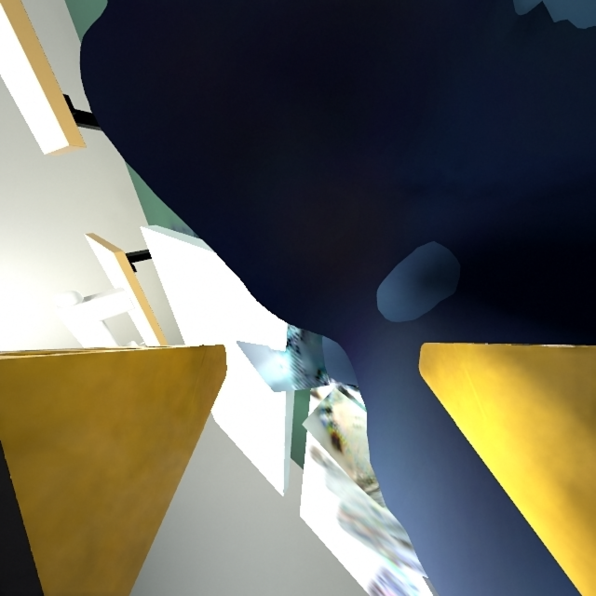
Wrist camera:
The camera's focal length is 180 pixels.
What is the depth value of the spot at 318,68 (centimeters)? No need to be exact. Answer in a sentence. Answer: It's about 11 cm away.
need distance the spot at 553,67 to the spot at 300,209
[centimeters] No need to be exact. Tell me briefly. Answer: Roughly 14 cm in a straight line.
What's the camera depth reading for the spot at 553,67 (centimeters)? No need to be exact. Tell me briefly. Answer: 8 cm or so.
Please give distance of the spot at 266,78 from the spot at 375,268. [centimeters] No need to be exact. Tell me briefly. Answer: Approximately 16 cm.
